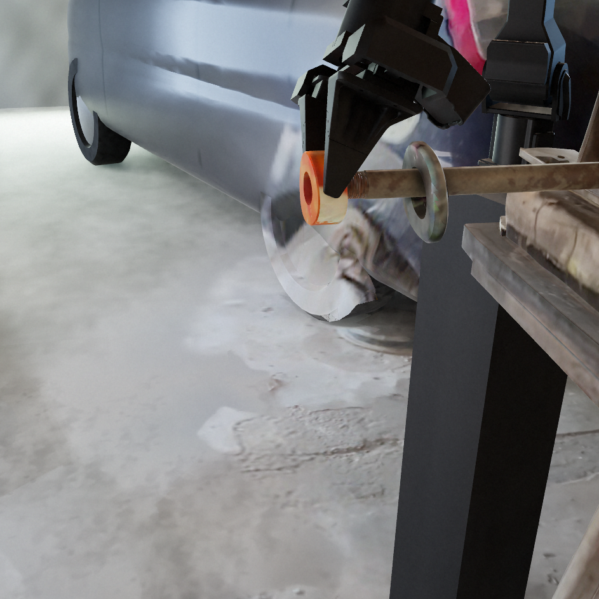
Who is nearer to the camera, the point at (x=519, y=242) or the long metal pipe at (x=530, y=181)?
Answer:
The long metal pipe at (x=530, y=181)
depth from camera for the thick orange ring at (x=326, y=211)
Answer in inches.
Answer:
About 19.4 inches
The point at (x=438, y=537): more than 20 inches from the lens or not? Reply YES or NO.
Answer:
YES
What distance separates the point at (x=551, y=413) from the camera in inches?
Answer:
About 37.2 inches
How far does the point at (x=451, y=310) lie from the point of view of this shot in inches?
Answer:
About 35.1 inches
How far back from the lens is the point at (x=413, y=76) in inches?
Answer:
About 16.6 inches
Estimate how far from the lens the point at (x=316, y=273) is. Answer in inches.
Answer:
About 82.6 inches
